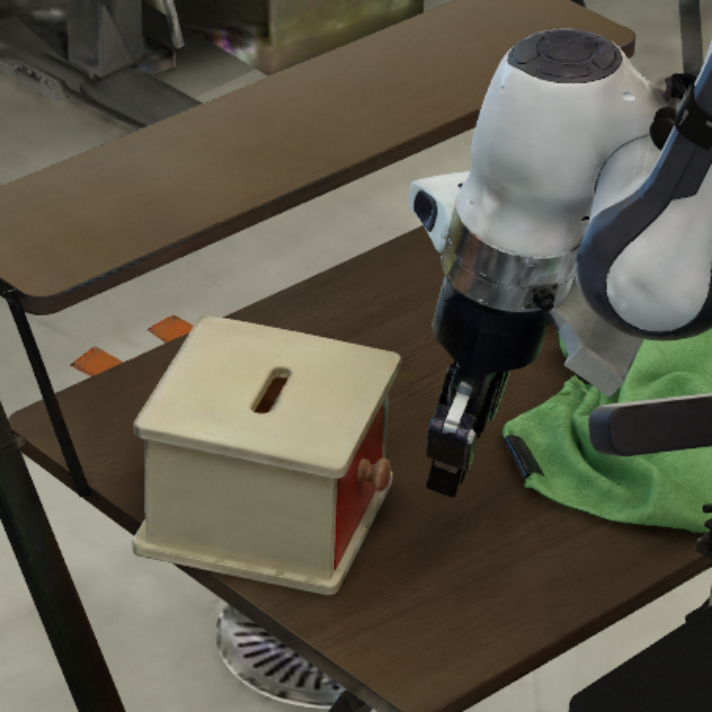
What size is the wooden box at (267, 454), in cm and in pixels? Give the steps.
True size ≈ 18.6 cm
Edge pixels: (133, 426), (391, 480)
Size in pixels = √((391 − 133)² + (480 − 426)²) = 264 px
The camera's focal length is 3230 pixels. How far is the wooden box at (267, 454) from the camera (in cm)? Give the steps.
Depth = focal length × true size / size in pixels = 3230 × 18.6 / 264 = 227.6 cm
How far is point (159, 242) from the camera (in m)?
2.349
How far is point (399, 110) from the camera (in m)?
2.521
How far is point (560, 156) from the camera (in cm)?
202.1
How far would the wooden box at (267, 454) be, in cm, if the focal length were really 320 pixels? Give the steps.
Depth = focal length × true size / size in pixels = 320 × 18.6 / 264 = 22.5 cm
